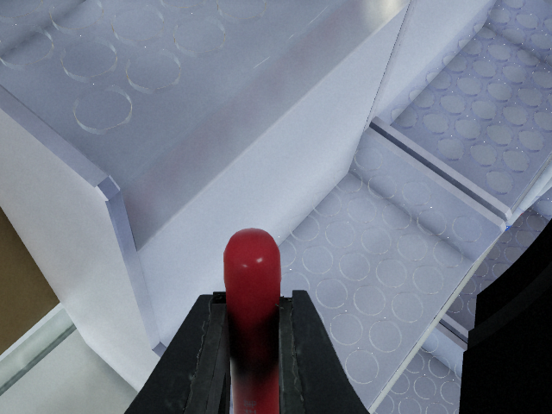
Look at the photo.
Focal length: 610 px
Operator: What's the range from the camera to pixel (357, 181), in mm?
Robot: 326
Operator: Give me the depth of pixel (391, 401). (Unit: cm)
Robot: 39.3
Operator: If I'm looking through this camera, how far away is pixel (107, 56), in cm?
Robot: 19.9
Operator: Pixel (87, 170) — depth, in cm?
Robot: 13.4
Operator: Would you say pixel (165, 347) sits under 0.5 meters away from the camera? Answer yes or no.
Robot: Yes
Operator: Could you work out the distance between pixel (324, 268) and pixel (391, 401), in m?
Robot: 0.143
